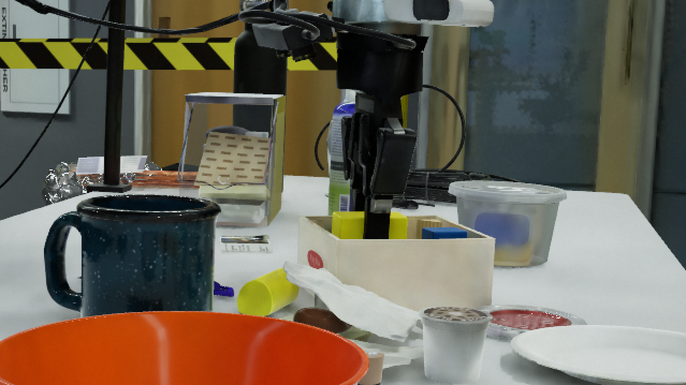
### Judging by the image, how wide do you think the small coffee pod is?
38 mm

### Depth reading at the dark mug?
804 mm

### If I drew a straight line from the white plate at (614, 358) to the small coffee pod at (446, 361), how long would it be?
144 mm

